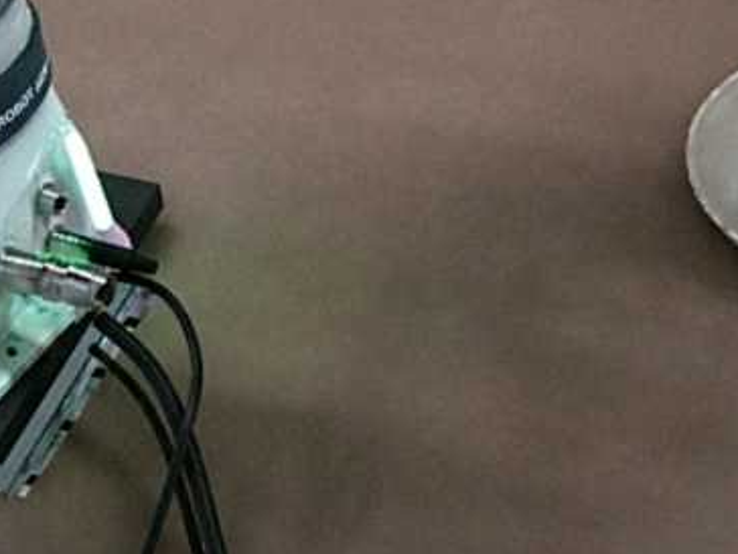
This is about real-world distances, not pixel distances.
**Question:** How far would I have to move to get from pixel (657, 9) to pixel (341, 540) in a straight line?
**Answer:** A string stretched from pixel (657, 9) to pixel (341, 540) would measure 45 cm.

**Question:** For this image, determine the depth of pixel (341, 540).
**Answer:** The camera's distance to pixel (341, 540) comes out to 117 cm.

**Question:** Report the depth value at pixel (195, 477).
**Answer:** The distance from the camera to pixel (195, 477) is 116 cm.

